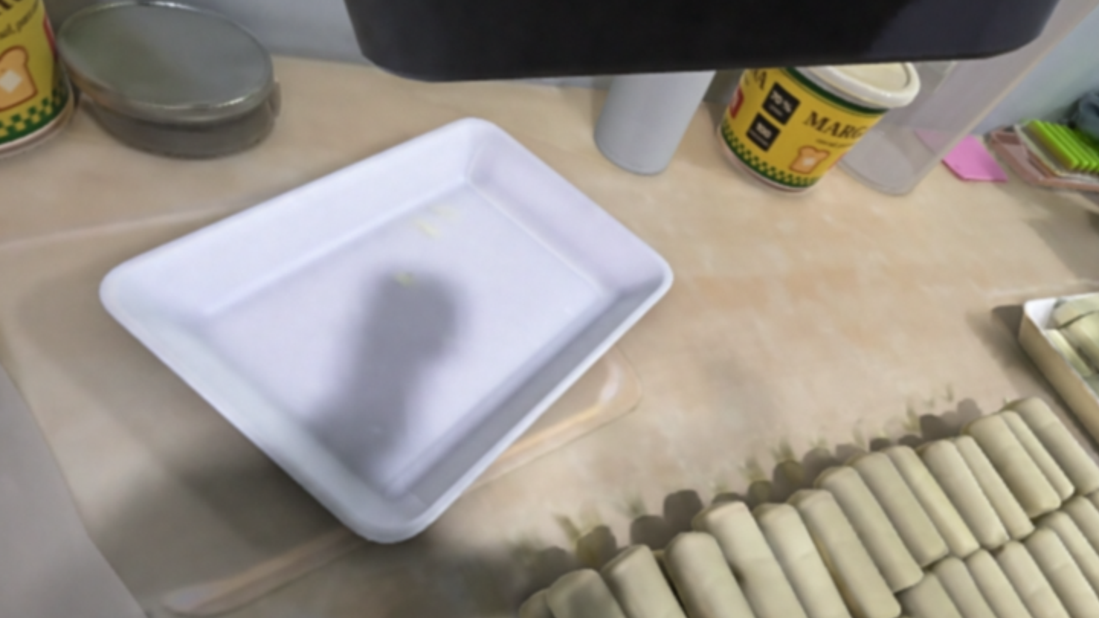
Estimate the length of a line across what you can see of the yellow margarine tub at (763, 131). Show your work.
True size ≈ 10.8 cm
Opposite edges: (730, 102), (844, 154)
Size in pixels = √((844 - 730)² + (154 - 102)²) = 125 px
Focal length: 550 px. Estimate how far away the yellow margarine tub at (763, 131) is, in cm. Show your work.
Distance = focal length × true size / size in pixels = 550 × 10.8 / 125 = 47.5 cm
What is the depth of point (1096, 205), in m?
0.75
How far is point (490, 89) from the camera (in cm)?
44.1
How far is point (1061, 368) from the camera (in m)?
0.46
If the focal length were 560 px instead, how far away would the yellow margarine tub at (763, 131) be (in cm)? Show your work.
Distance = focal length × true size / size in pixels = 560 × 10.8 / 125 = 48.4 cm
